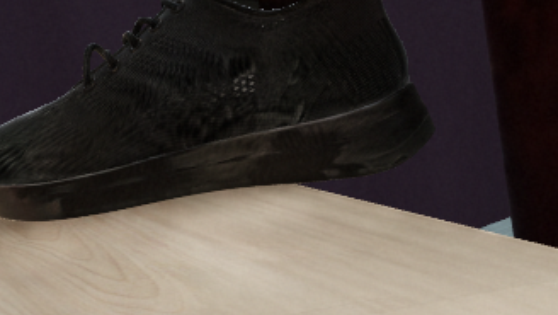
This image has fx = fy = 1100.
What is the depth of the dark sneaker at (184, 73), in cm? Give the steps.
Real size ≈ 10.6 cm
Opposite edges: (169, 0), (210, 192)
Size in pixels = √((210 - 169)² + (192 - 0)²) = 196 px
Distance from the camera = focal length × real size / size in pixels = 1100 × 10.6 / 196 = 59.5 cm
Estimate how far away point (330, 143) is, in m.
0.570
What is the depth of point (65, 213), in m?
0.621
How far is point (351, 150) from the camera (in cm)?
56.7
